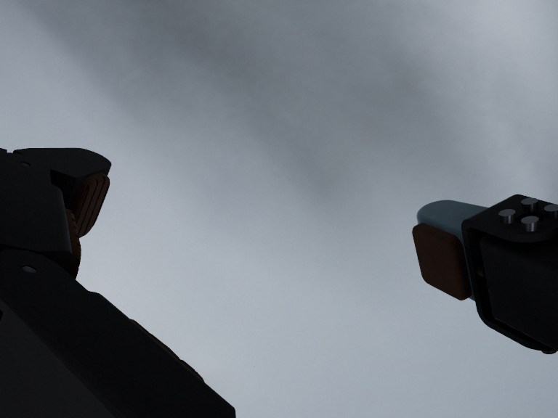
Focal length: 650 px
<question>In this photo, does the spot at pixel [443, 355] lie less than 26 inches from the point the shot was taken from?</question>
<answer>yes</answer>
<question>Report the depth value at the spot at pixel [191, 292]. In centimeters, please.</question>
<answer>39.3 centimeters</answer>
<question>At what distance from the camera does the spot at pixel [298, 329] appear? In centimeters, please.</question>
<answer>40.1 centimeters</answer>
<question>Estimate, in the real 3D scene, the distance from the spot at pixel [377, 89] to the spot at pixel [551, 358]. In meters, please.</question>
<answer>0.206 meters</answer>
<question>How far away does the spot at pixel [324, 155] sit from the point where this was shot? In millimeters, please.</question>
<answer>341 millimeters</answer>
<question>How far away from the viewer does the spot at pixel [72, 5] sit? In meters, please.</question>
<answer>0.312 meters</answer>
